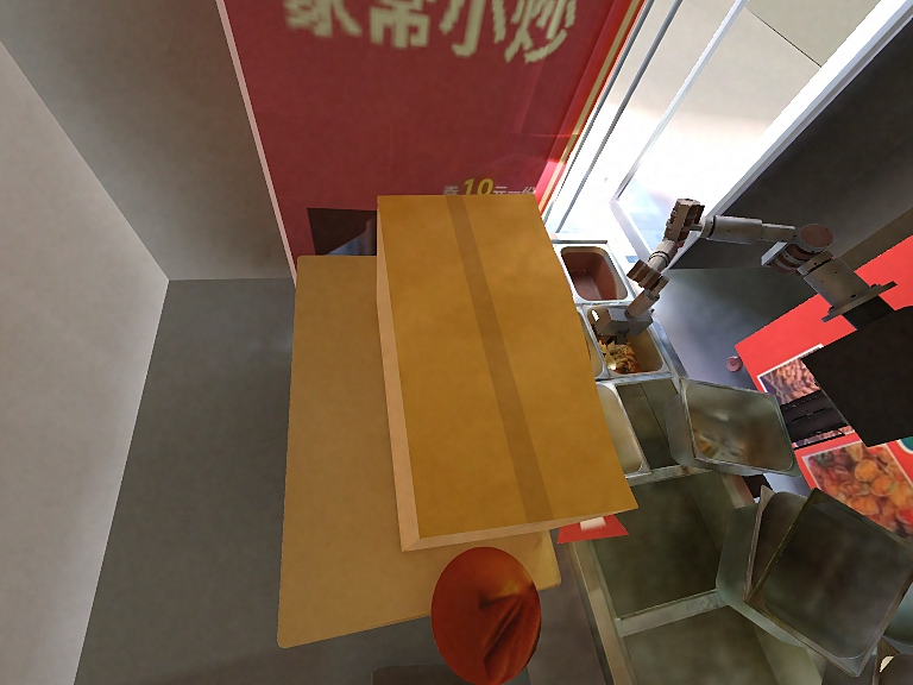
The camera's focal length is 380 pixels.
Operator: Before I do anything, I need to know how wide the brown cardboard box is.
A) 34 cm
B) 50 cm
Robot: B)
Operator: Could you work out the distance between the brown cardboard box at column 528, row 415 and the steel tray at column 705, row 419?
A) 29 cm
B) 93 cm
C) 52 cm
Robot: B)
